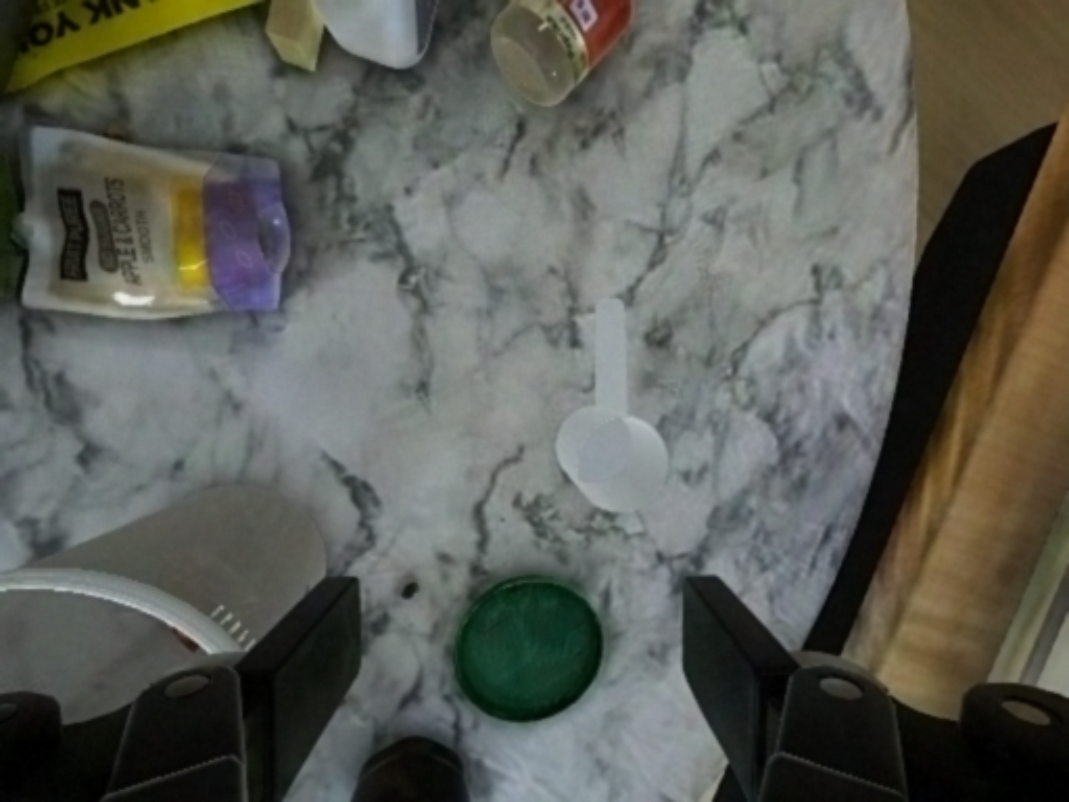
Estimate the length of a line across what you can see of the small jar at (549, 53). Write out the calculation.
Physical span ≈ 5.3 cm
Endpoints: (492, 53), (604, 53)
Apparent span = 604 - 492 = 112 px
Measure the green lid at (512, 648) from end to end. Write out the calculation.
Physical span ≈ 8.8 cm
Endpoints: (453, 648), (603, 648)
Apparent span = 603 - 453 = 150 px
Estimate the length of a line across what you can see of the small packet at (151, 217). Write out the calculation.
Physical span ≈ 7.6 cm
Endpoints: (141, 319), (159, 148)
Apparent span = √((159 - 141)² + (319 - 148)²) = 172 px
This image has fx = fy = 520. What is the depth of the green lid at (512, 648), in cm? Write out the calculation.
Distance from the camera = focal length × physical span / apparent span = 520 × 8.8 / 150 = 30.5 cm
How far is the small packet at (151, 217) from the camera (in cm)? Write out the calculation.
Distance from the camera = focal length × physical span / apparent span = 520 × 7.6 / 172 = 23.0 cm
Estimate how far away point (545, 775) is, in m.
0.317
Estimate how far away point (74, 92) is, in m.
0.235
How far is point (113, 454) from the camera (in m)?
0.256
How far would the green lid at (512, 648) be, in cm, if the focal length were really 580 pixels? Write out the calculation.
Distance from the camera = focal length × physical span / apparent span = 580 × 8.8 / 150 = 34.0 cm
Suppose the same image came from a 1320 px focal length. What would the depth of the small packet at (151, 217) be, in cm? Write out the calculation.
Distance from the camera = focal length × physical span / apparent span = 1320 × 7.6 / 172 = 58.3 cm
